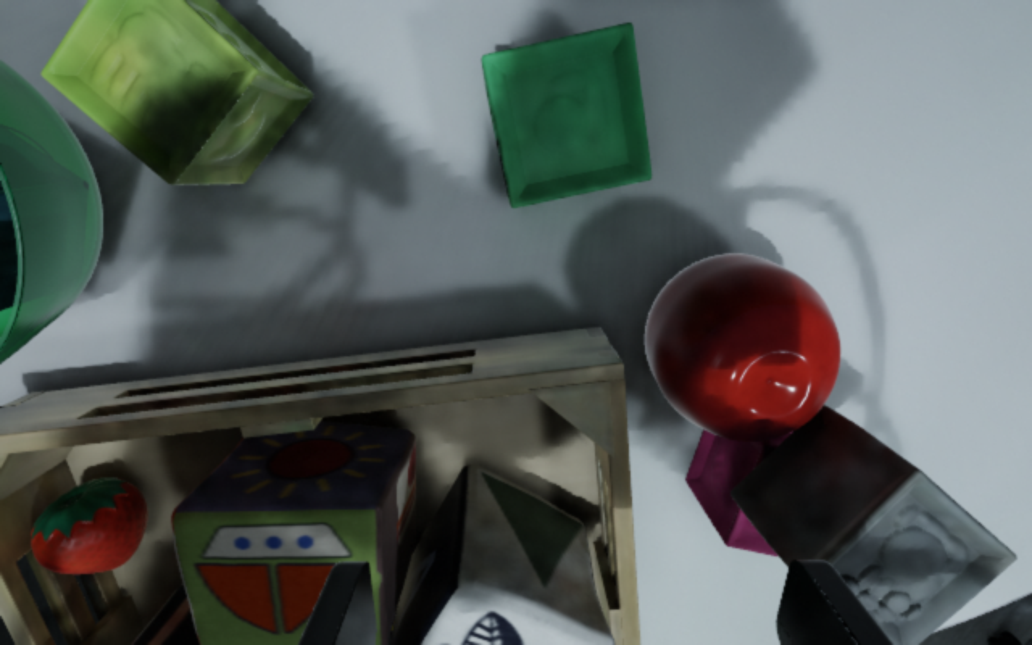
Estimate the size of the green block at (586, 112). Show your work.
Actual span ~ 5.4 cm
Edge pixels: (493, 131), (643, 101)
Span in pixels = sqrt((643 - 493)**2 + (131 - 101)**2) = 153 px
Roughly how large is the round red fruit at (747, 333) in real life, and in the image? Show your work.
Actual span ~ 7.1 cm
Edge pixels: (701, 428), (781, 267)
Span in pixels = sqrt((781 - 701)**2 + (428 - 267)**2) = 180 px
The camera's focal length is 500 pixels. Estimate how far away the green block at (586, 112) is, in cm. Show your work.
Depth = focal length * actual span / span in pixels = 500 * 5.4 / 153 = 17.6 cm
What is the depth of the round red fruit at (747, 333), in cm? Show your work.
Depth = focal length * actual span / span in pixels = 500 * 7.1 / 180 = 19.7 cm
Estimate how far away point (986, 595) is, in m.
0.31
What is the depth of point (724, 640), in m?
0.32
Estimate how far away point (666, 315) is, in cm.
20.8
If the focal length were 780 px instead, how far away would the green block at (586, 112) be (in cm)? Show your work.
Depth = focal length * actual span / span in pixels = 780 * 5.4 / 153 = 27.5 cm
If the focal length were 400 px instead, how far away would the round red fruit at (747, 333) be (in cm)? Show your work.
Depth = focal length * actual span / span in pixels = 400 * 7.1 / 180 = 15.8 cm
